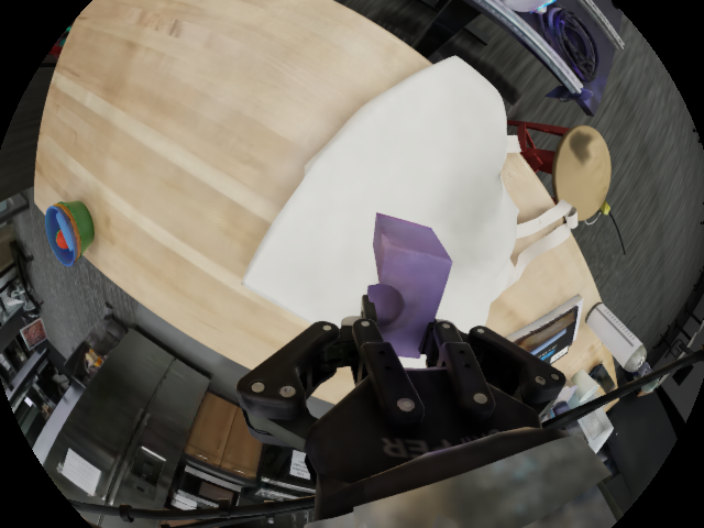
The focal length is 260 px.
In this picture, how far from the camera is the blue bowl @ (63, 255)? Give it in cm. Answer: 26.6 cm
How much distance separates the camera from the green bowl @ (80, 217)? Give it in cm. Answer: 26.3 cm
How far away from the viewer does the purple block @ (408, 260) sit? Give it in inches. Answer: 4.4 in
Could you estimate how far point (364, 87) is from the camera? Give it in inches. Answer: 9.7 in
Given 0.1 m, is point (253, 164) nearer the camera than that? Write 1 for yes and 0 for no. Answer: 0
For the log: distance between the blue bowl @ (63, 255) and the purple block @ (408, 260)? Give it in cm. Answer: 61.3 cm
